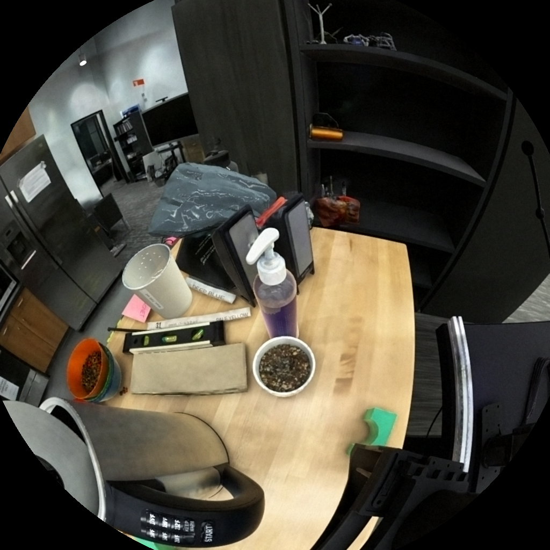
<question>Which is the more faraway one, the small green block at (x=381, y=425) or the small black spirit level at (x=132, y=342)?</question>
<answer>The small black spirit level.</answer>
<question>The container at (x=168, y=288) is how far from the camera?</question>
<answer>The camera is 31.2 cm from the container at (x=168, y=288).</answer>
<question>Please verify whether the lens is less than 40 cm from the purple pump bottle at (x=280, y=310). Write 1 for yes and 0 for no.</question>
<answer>1</answer>
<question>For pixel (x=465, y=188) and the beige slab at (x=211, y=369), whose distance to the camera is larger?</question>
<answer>Pixel (x=465, y=188).</answer>
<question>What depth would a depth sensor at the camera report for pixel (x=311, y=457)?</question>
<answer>It's roughly 20.3 cm from the lens.</answer>
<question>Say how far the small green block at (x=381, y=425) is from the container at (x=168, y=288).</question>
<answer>About 37.8 cm.</answer>
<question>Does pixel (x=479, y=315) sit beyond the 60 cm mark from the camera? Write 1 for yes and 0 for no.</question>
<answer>1</answer>
